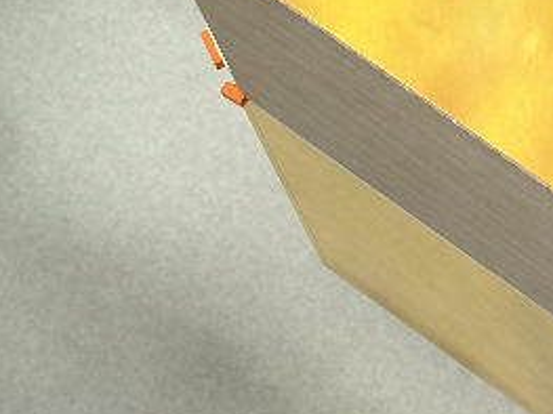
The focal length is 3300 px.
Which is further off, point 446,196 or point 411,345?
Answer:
That's point 411,345.
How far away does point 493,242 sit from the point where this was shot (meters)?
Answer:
Estimated at 2.69 meters.
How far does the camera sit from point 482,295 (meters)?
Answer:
Roughly 2.95 meters.
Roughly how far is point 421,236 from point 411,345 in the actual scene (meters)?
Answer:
0.49 meters
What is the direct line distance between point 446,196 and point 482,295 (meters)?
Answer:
They're about 0.31 meters apart.
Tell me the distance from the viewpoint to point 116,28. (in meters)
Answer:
3.54 meters or so.
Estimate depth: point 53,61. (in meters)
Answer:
That's 3.54 meters.
